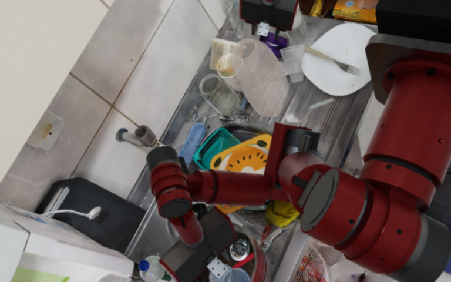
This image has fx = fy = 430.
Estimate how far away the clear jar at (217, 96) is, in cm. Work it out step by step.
Physical span ~ 8.0 cm
Endpoints: (209, 104), (229, 85)
Span in the image = sqrt((229 - 209)**2 + (104 - 85)**2) = 28 px
Depth = focal length * physical span / span in the image = 430 * 8.0 / 28 = 122.9 cm
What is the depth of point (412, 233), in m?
0.530
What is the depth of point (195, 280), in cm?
85.6
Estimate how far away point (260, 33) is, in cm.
117.9
